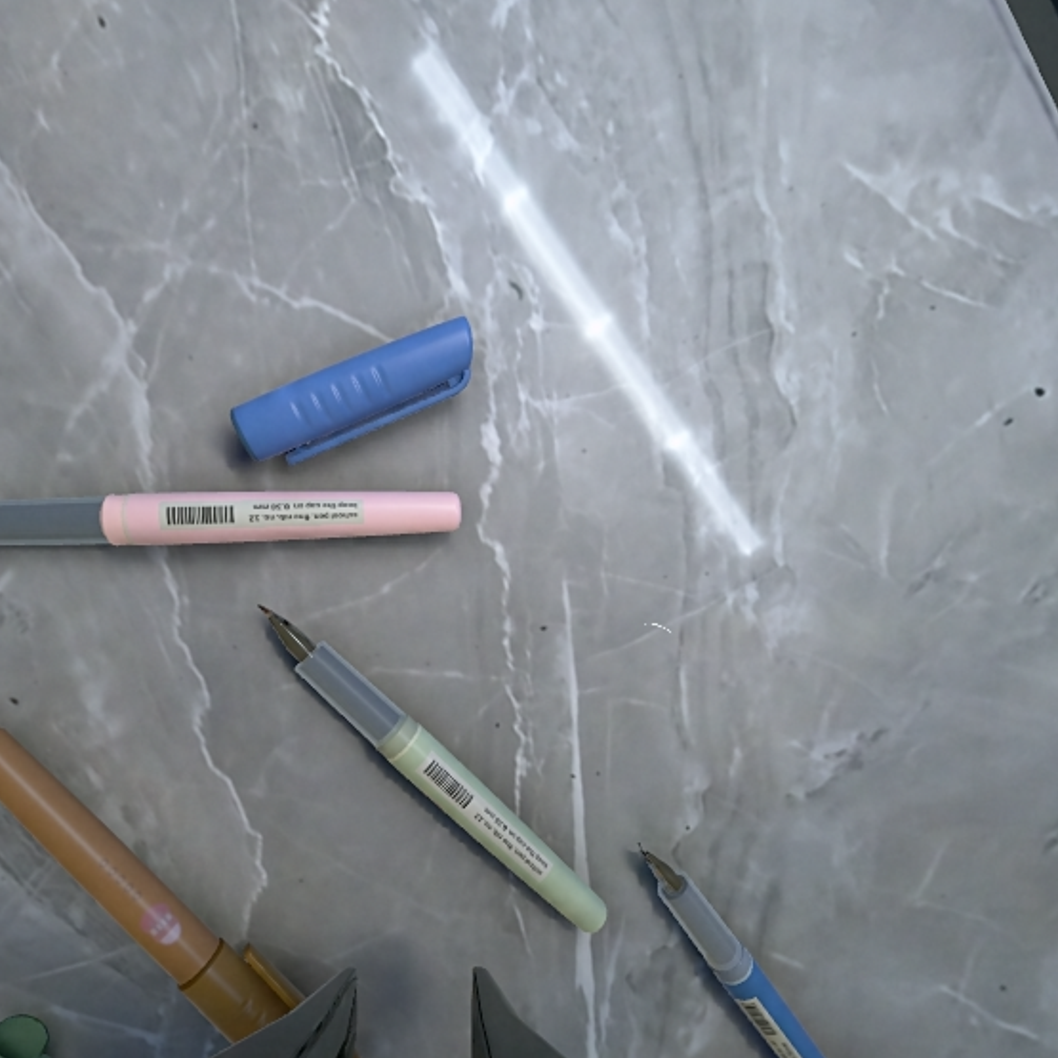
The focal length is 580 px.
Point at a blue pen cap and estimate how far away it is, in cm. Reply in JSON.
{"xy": [347, 412], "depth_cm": 13.4}
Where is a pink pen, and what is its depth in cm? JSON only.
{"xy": [109, 527], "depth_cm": 12.8}
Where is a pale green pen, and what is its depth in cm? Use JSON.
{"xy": [336, 689], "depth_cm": 14.0}
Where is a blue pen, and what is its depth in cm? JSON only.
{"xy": [673, 883], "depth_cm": 16.1}
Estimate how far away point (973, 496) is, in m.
0.176
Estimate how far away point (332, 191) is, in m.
0.140
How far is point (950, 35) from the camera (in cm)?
16.1
